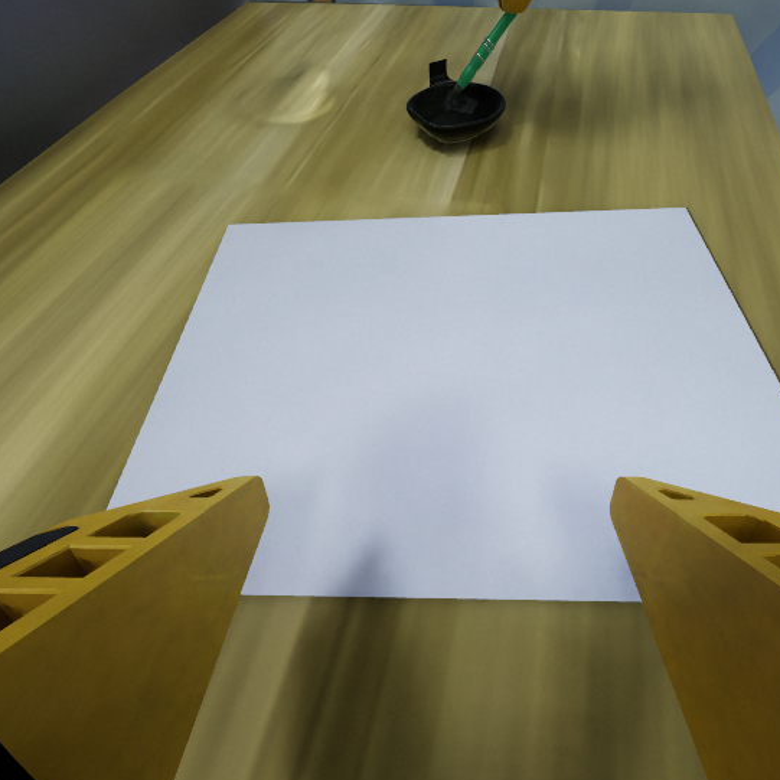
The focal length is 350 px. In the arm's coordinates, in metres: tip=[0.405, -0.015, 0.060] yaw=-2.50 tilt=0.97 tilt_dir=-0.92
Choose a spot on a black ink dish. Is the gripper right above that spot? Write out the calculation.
Black ink dish: at (436, 103)
Where the gripper would land: (439, 515)
Gap right in the image ≈ 0.001 m
Gap up in the image ≈ 0.319 m
Image right, in the arm's axes = (cos(yaw), sin(yaw)) = (cos(-2.50), sin(-2.50)) = (-0.801, -0.598)
Image up, in the arm's axes = (-sin(yaw), cos(yaw)) = (0.598, -0.801)
Move = gap right · image right + gap up · image up = 0.001 · (-0.801, -0.598) + 0.319 · (0.598, -0.801) = (0.190, -0.256) m
Goal = tip + move = (0.405, -0.015) + (0.190, -0.256) = (0.595, -0.271) m
Length of the move = √(0.190² + (-0.256)²) = 0.319 m
Lined up (within 0.02 m)? 0.319 ≥ 0.02, so no
